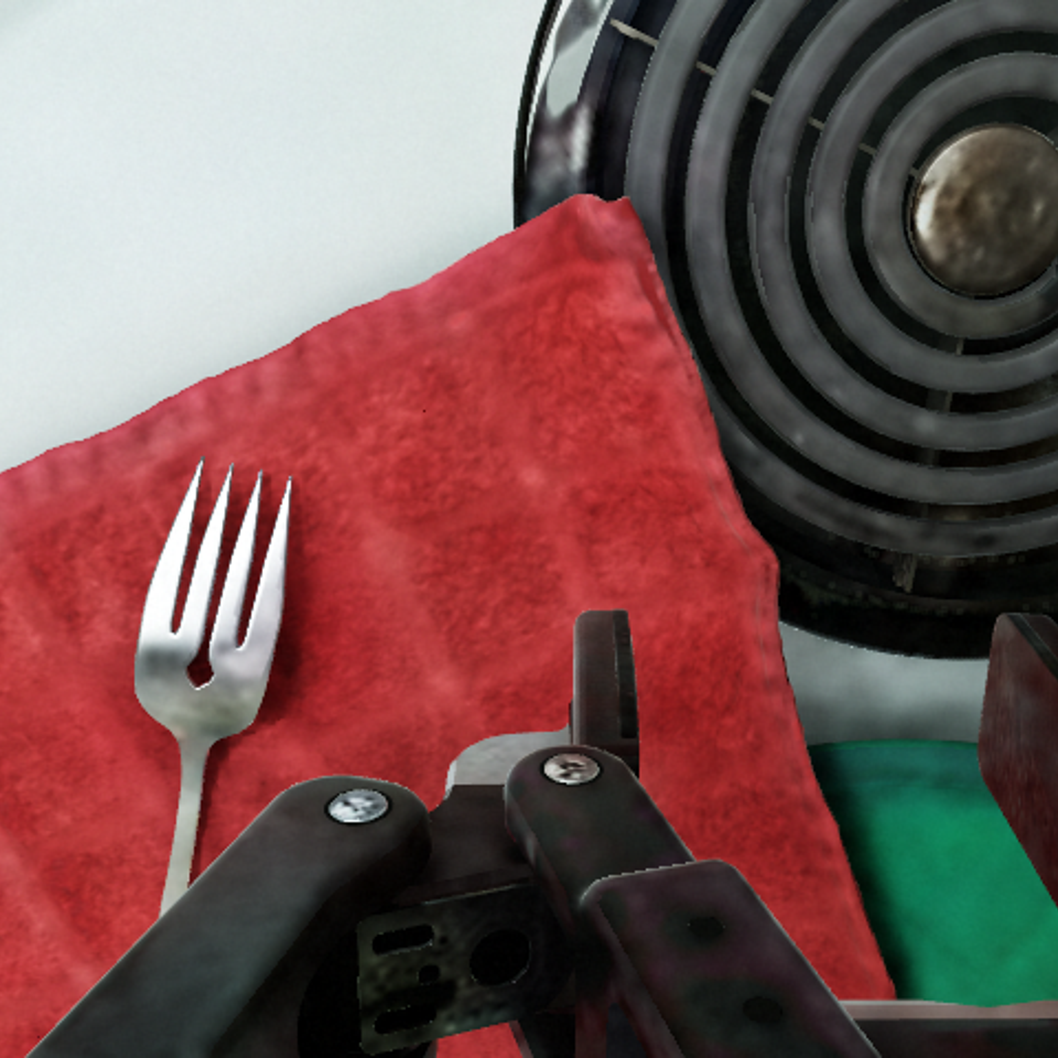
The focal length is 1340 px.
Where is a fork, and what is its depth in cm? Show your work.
Pixel: (223, 695)
Opposite edges: (134, 676), (259, 704)
Span in pixels = sqrt((259 - 134)^2 + (704 - 676)^2) = 128 px
Actual span: about 2.5 cm
Depth = focal length * actual span / span in pixels = 1340 * 2.5 / 128 = 26.2 cm
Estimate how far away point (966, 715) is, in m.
0.294
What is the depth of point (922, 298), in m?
0.251
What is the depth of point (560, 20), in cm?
24.2
